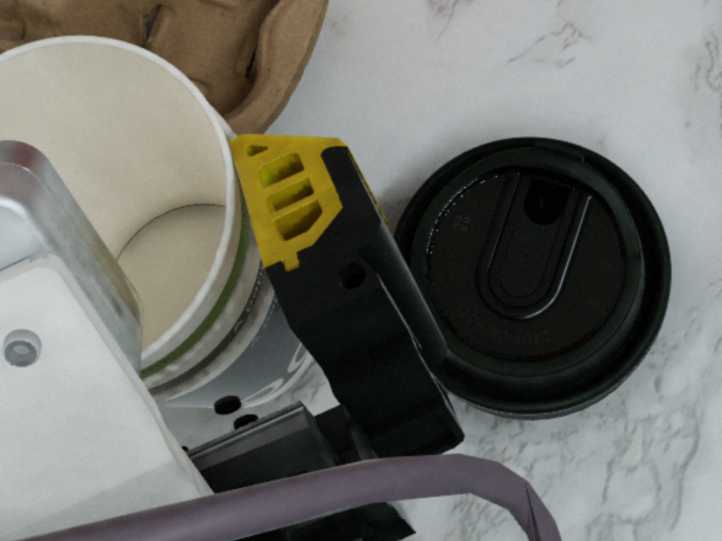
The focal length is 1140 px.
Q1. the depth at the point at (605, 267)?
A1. Estimated at 13.6 inches.

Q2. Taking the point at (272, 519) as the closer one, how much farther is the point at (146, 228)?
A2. I'd say 9.3 inches.

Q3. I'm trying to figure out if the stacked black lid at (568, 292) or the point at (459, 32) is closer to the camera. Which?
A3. The stacked black lid at (568, 292), by the look of it.

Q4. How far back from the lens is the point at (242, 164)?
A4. Approximately 10.5 inches.

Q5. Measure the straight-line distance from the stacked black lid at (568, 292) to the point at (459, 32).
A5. Around 5.0 inches, point to point.

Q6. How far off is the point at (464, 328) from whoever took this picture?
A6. Roughly 13.7 inches from the viewpoint.

